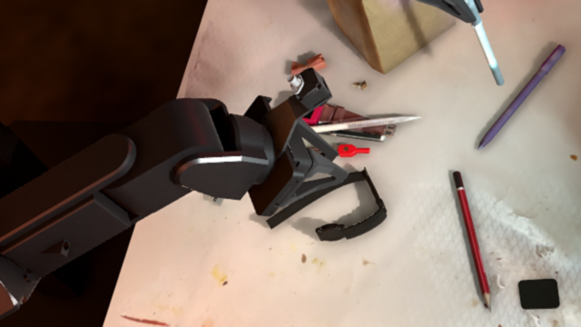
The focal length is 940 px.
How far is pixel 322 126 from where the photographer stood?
1.097m

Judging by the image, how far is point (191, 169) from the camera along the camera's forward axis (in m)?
0.809

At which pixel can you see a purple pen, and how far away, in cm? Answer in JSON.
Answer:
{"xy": [532, 84], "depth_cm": 106.0}

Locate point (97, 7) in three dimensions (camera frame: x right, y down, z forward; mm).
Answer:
(-495, -399, 2408)

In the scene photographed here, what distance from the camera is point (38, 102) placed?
2.293 meters

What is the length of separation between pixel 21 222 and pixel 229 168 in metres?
0.187

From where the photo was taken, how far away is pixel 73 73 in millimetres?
2312

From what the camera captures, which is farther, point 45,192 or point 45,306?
point 45,306

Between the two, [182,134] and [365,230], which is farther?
[365,230]

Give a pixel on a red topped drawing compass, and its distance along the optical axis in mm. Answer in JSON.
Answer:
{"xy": [344, 149], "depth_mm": 1082}

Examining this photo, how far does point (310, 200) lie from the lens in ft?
3.485

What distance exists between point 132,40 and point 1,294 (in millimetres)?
1564

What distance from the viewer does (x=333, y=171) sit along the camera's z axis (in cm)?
91.5

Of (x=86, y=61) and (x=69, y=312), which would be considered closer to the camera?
(x=69, y=312)

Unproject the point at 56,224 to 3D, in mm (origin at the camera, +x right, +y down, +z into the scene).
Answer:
(-204, 54, 821)

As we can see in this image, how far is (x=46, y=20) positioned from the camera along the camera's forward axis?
2434mm

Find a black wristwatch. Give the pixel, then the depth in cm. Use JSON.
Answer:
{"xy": [334, 232], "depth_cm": 101.6}

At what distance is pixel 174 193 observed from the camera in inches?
33.19

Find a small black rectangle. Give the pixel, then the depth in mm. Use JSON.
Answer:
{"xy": [539, 289], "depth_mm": 943}

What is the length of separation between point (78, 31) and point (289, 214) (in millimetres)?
1479

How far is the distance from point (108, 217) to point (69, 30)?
1652 mm

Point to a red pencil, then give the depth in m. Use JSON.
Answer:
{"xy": [458, 178], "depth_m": 1.025}
